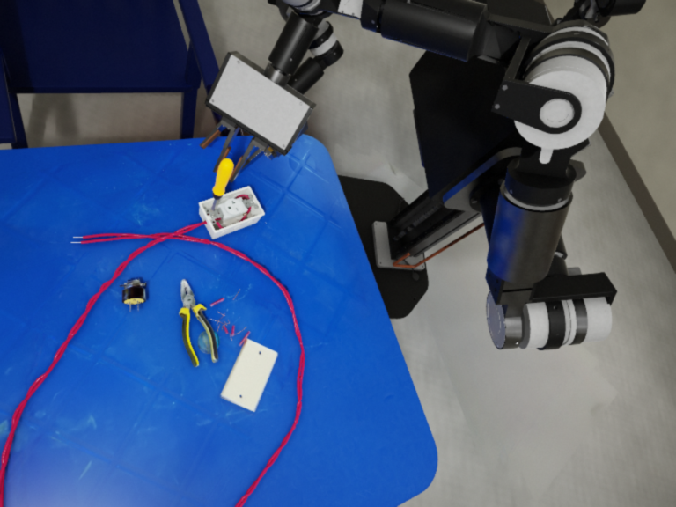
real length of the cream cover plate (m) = 0.115
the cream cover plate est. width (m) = 0.069
